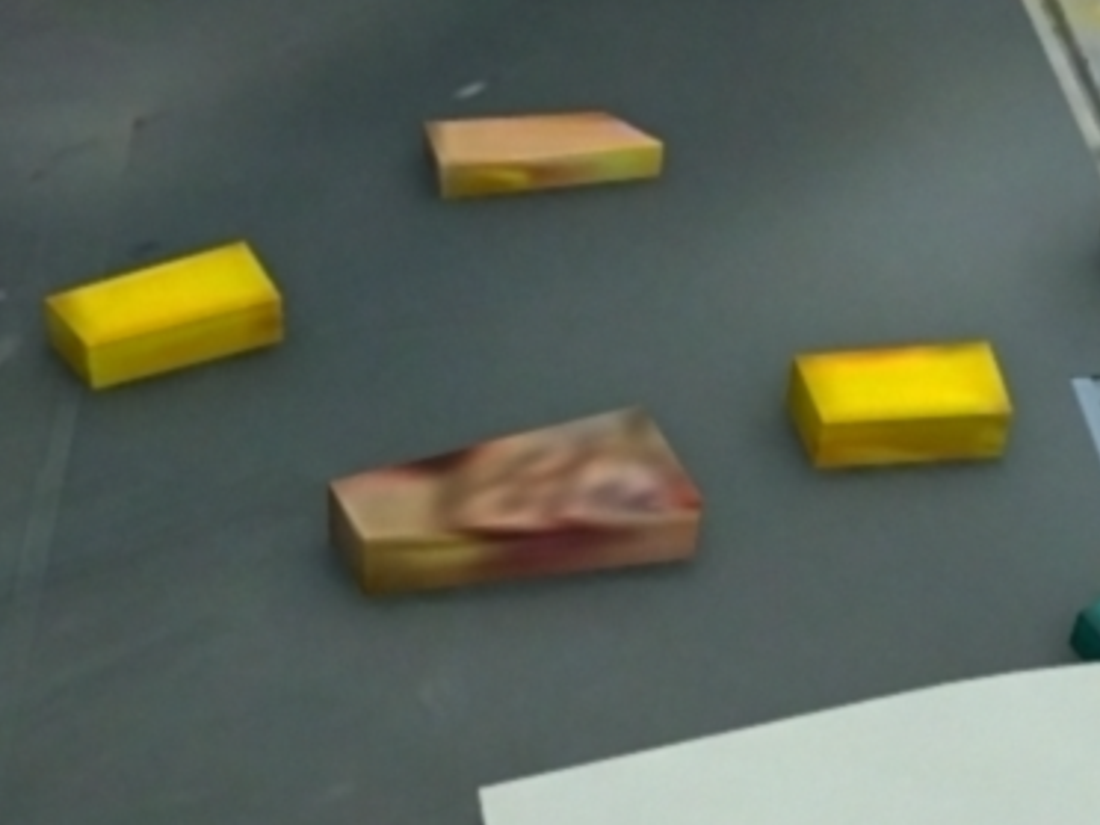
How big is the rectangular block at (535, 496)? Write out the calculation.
Actual size ≈ 9.7 cm
Edges: (328, 521), (688, 479)
Size in pixels = sqrt((688 - 328)^2 + (521 - 479)^2) = 362 px
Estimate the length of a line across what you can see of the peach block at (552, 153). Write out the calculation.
Actual size ≈ 8.0 cm
Edges: (425, 160), (662, 147)
Size in pixels = sqrt((662 - 425)^2 + (160 - 147)^2) = 237 px
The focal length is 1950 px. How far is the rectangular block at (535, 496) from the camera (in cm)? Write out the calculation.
Distance = focal length * actual size / size in pixels = 1950 * 9.7 / 362 = 52.3 cm
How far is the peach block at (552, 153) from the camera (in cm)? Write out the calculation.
Distance = focal length * actual size / size in pixels = 1950 * 8.0 / 237 = 65.8 cm
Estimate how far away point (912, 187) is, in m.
0.694
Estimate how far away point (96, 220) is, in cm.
62.5
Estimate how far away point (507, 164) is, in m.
0.655
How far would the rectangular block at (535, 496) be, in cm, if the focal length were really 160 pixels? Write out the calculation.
Distance = focal length * actual size / size in pixels = 160 * 9.7 / 362 = 4.3 cm
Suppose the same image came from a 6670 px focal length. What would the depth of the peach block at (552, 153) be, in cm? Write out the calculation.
Distance = focal length * actual size / size in pixels = 6670 * 8.0 / 237 = 225.1 cm
